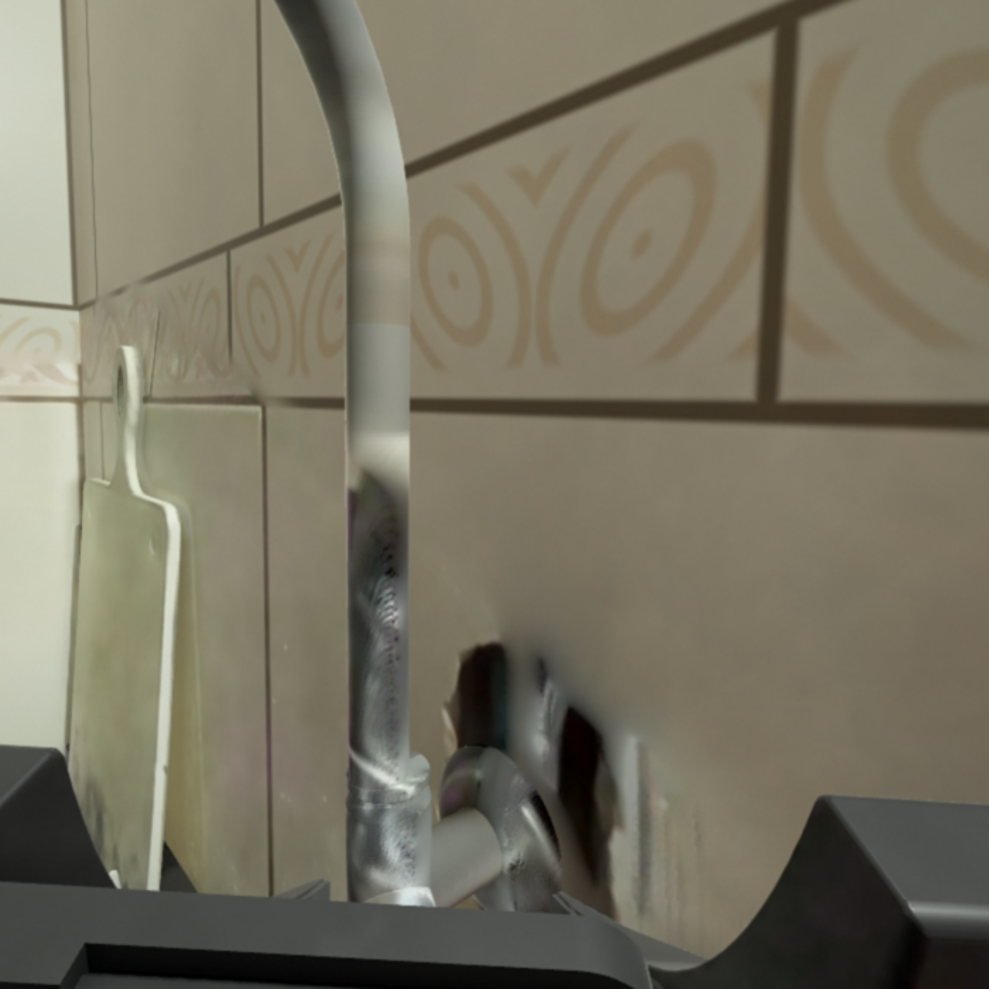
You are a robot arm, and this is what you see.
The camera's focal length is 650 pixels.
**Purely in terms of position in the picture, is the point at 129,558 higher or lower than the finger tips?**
higher

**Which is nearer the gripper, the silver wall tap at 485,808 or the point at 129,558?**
the silver wall tap at 485,808

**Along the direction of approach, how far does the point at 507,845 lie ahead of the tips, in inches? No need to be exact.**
2 in

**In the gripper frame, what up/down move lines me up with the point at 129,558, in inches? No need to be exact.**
down by 3 in

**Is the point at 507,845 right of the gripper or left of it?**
right

